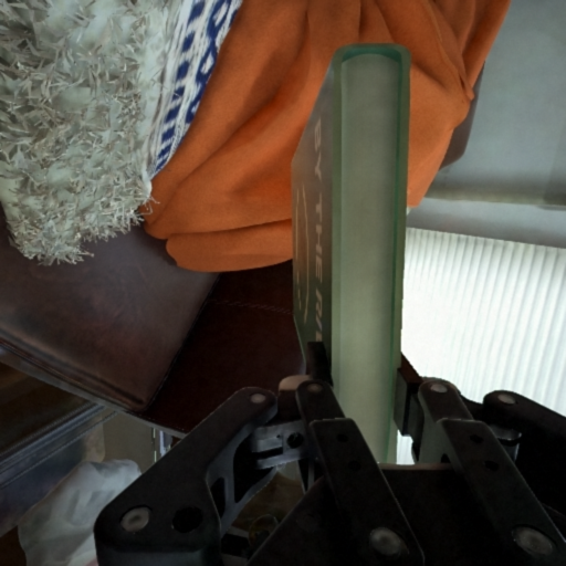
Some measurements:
hand lateral shift for pixel 31,216: 21.5 cm left
Fingers up or down in cam image for pixel 31,216: up
TCP to pixel 31,216 along tool axis: 12.3 cm
